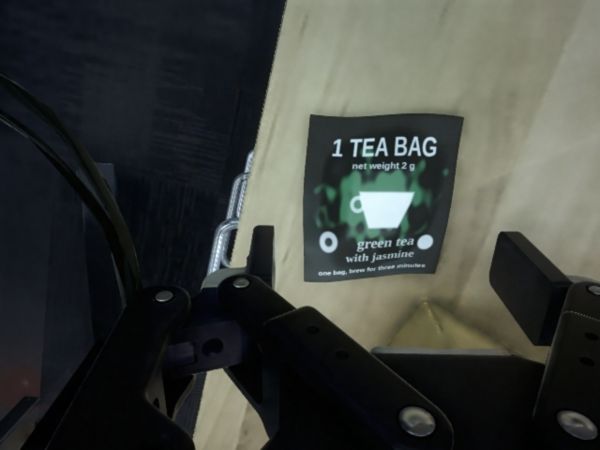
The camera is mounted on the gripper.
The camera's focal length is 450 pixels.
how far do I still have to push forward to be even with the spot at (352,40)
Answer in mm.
~37 millimeters
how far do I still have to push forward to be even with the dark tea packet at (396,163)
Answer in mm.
~29 millimeters
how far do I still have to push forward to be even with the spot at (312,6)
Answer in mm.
~38 millimeters
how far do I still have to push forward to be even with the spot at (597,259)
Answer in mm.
~29 millimeters
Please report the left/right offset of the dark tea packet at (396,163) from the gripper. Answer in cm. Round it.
right by 1 centimeter
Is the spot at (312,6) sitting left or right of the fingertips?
left
